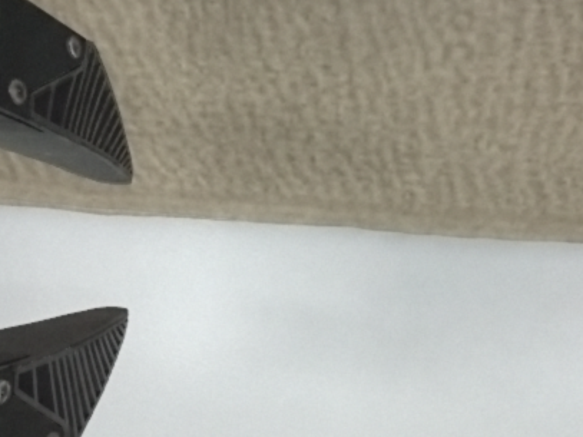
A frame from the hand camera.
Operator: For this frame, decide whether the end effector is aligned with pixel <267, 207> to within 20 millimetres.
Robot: No.
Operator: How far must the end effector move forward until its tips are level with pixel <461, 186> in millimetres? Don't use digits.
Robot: Forty millimetres.
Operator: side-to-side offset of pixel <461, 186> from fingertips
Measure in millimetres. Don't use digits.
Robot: Right one hundred sixteen millimetres.
